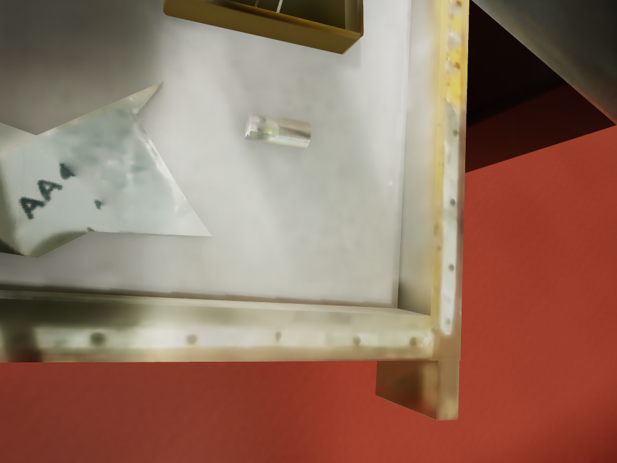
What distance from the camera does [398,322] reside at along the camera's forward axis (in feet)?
0.896

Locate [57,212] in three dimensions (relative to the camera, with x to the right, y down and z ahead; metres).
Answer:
(-0.129, -0.010, 0.235)

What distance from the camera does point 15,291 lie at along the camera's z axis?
0.221m

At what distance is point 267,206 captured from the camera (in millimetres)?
284

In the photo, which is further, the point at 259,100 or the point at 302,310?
the point at 259,100

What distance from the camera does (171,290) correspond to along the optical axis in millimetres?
256

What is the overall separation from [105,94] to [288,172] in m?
0.113

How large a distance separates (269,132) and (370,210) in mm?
89

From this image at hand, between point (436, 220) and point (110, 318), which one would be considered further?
point (436, 220)

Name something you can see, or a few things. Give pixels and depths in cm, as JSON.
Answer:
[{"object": "pale lettered wrapper", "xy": [55, 184], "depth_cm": 23.6}]

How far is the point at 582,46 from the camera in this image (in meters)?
0.027

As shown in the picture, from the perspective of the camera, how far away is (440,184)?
0.297 metres

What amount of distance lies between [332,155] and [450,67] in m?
0.101

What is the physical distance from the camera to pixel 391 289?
0.314 m

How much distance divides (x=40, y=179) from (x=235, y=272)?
0.113 meters

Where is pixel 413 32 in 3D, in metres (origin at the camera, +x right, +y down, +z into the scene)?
(0.077, -0.146, 0.338)

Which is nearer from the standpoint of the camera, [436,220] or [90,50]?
[90,50]

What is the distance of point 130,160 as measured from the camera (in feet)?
0.828
